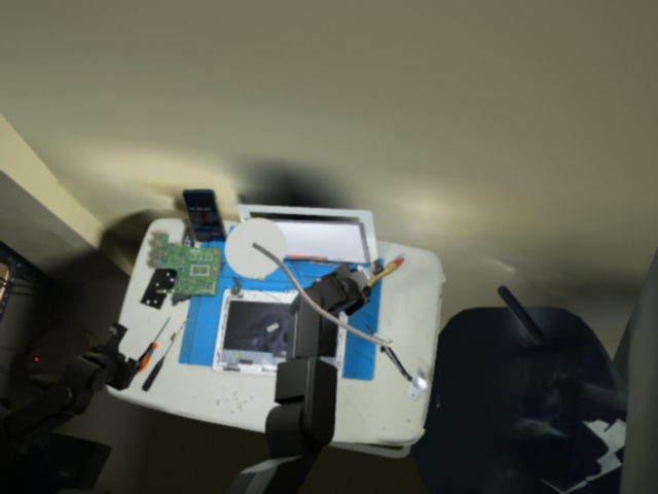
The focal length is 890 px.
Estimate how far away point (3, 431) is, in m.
1.803
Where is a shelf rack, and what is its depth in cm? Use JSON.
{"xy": [11, 258], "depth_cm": 277.7}
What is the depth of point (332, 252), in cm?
207.2
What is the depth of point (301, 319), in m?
1.799
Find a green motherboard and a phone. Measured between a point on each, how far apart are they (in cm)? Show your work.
Green motherboard: pixel (205, 272), depth ≈ 213.5 cm
Phone: pixel (210, 228), depth ≈ 214.8 cm
Difference in the image plane ≈ 10.4 cm
Depth difference = 214.8 − 213.5 = 1.3 cm
Straight-line distance = √(difference in the image plane² + depth difference²) = √(10.4² + 1.3²) = 10.5 cm
